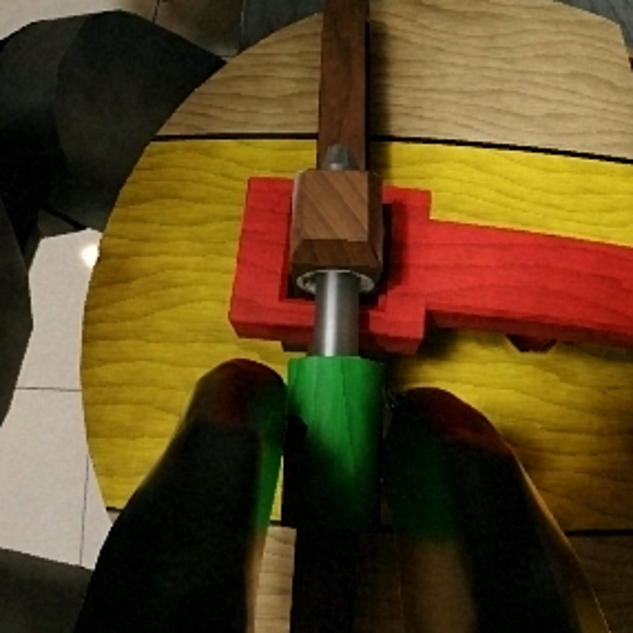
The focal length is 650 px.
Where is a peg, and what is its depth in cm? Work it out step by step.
Location: (339, 450)
Edges: (288, 400), (382, 403)
Size in the image = √((382 − 288)² + (403 − 400)²) = 94 px
True size ≈ 1.4 cm
Distance from the camera = focal length × true size ÷ size in the image = 650 × 1.4 ÷ 94 = 9.7 cm
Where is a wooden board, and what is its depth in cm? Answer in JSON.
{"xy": [552, 69], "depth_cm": 14.6}
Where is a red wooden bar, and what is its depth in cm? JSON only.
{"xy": [545, 268], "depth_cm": 10.6}
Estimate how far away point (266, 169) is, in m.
0.15
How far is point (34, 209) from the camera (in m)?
0.25
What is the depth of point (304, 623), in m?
0.11
